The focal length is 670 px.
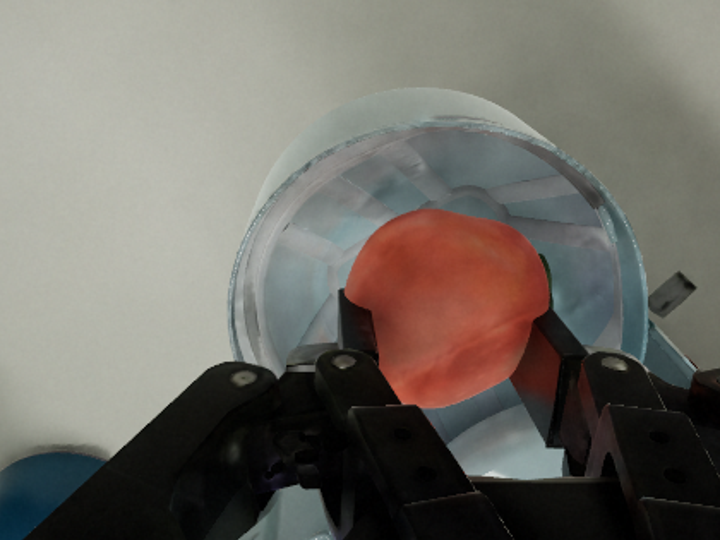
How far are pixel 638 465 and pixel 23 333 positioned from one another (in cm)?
39.2

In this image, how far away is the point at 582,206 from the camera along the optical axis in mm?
191

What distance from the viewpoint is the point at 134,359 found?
41.1 cm

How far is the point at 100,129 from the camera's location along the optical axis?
13.75 inches

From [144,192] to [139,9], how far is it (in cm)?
9.7

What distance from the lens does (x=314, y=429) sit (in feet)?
0.397

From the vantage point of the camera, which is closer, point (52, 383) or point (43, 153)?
point (43, 153)

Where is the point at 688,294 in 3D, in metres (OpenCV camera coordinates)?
(0.194, 0.014, 0.409)

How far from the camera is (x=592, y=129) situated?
0.363m

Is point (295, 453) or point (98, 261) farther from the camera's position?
point (98, 261)

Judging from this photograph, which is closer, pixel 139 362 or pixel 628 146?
pixel 628 146

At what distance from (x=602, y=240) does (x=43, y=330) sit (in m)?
0.337

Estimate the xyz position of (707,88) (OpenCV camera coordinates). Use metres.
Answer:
(0.180, -0.095, 0.357)

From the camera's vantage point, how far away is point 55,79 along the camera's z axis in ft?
1.106

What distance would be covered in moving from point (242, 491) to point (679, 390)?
0.276 feet

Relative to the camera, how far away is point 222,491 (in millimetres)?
105

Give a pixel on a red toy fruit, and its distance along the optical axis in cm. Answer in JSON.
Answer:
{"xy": [448, 297], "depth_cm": 14.4}

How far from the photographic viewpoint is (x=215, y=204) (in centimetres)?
37.1
